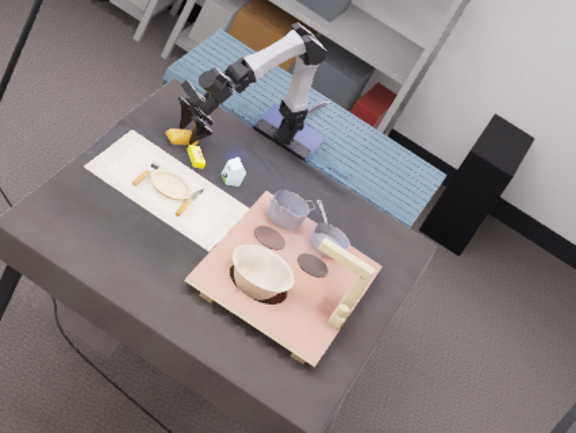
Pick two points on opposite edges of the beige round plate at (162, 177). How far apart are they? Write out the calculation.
Physical size ≈ 12.7 cm
Opposite edges: (152, 173), (188, 197)
Size in the image = sqrt((188 - 152)^2 + (197 - 173)^2) = 43 px
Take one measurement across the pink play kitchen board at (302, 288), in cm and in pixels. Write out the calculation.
Physical size ≈ 42.2 cm
Opposite edges: (224, 236), (347, 318)
Size in the image = sqrt((347 - 224)^2 + (318 - 236)^2) = 148 px
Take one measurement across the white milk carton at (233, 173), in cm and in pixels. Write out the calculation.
Physical size ≈ 8.2 cm
Opposite edges: (227, 161), (239, 185)
Size in the image = sqrt((239 - 227)^2 + (185 - 161)^2) = 27 px
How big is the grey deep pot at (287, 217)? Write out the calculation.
Physical size ≈ 12.1 cm
Opposite edges: (269, 199), (304, 220)
Size in the image = sqrt((304 - 269)^2 + (220 - 199)^2) = 41 px
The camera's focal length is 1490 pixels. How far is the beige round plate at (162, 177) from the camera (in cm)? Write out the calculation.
Depth = focal length * physical size / size in the image = 1490 * 12.7 / 43 = 440.1 cm
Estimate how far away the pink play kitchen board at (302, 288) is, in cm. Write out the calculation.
Depth = focal length * physical size / size in the image = 1490 * 42.2 / 148 = 424.9 cm
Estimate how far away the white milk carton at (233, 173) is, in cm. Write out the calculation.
Depth = focal length * physical size / size in the image = 1490 * 8.2 / 27 = 452.5 cm
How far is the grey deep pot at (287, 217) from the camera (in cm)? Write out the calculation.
Depth = focal length * physical size / size in the image = 1490 * 12.1 / 41 = 439.7 cm
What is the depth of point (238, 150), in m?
4.684
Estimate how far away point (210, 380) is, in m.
3.812
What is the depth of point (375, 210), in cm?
476.3
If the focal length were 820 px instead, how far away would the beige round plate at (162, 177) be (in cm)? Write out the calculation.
Depth = focal length * physical size / size in the image = 820 * 12.7 / 43 = 242.2 cm
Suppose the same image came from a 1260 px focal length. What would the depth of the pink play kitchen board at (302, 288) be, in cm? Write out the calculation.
Depth = focal length * physical size / size in the image = 1260 * 42.2 / 148 = 359.3 cm
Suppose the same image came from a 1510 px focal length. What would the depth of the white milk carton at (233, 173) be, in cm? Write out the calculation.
Depth = focal length * physical size / size in the image = 1510 * 8.2 / 27 = 458.6 cm
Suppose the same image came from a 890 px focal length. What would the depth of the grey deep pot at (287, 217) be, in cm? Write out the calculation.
Depth = focal length * physical size / size in the image = 890 * 12.1 / 41 = 262.7 cm
